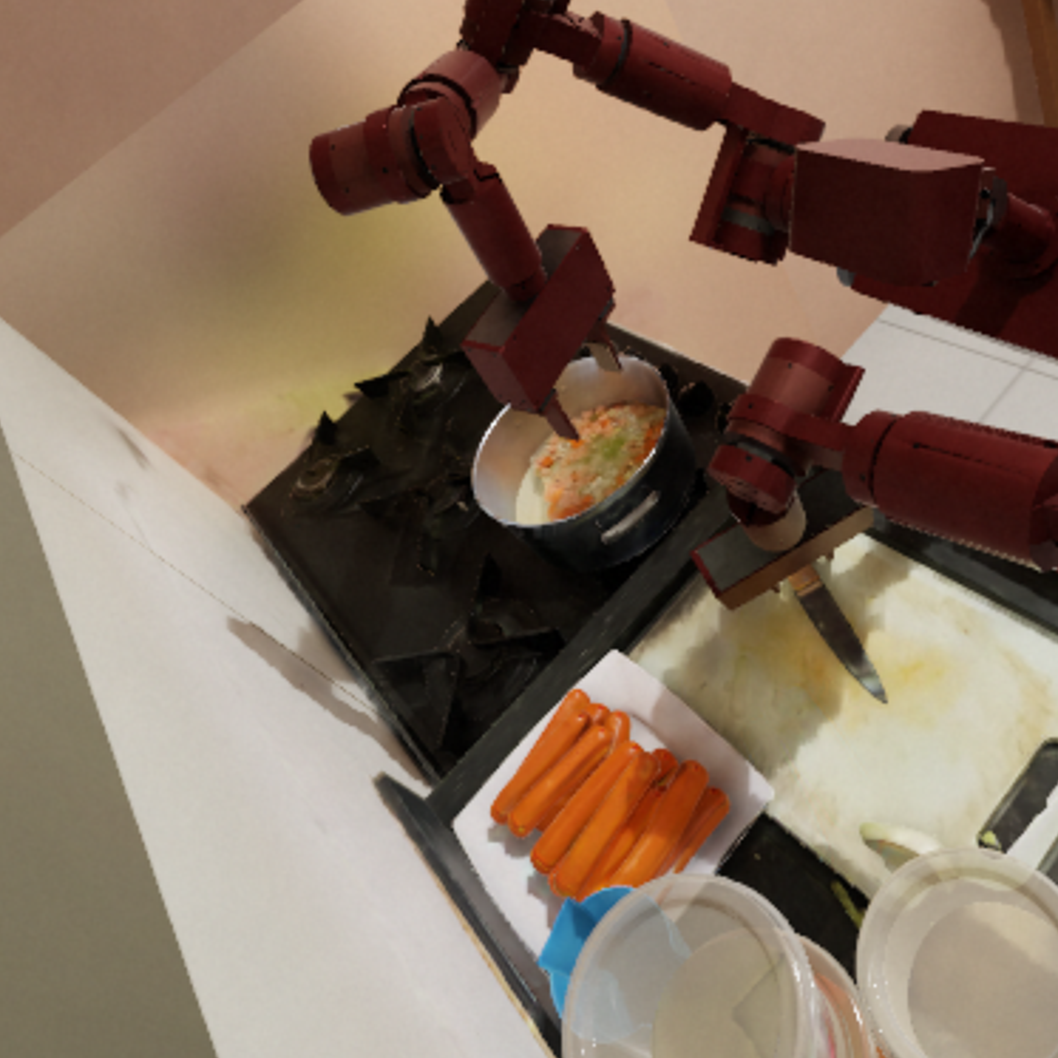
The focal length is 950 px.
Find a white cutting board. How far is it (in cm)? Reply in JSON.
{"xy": [835, 733], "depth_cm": 77.9}
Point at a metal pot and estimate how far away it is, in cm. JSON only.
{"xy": [642, 509], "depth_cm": 97.3}
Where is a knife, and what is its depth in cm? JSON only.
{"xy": [812, 602], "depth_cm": 86.3}
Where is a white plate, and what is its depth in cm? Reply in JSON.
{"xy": [747, 784], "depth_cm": 76.8}
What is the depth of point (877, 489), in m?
0.529
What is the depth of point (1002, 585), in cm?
78.5
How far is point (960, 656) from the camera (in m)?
0.775
